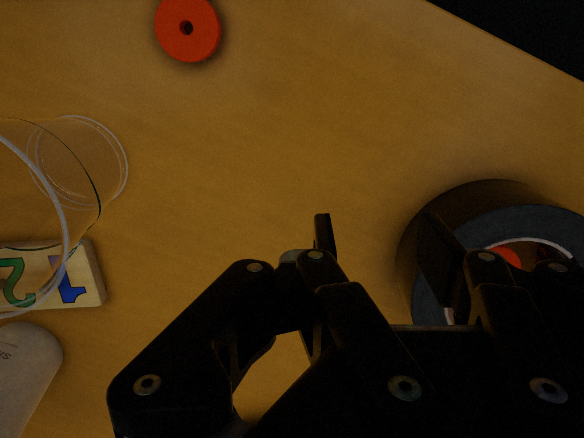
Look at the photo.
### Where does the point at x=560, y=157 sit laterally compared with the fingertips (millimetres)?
About 133 millimetres to the right.

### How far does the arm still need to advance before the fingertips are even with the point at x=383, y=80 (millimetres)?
Estimated 100 millimetres.

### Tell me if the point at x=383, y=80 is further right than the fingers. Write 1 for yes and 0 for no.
1

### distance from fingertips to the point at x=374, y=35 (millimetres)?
It measures 127 millimetres.

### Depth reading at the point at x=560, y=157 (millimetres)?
It's about 254 millimetres away.

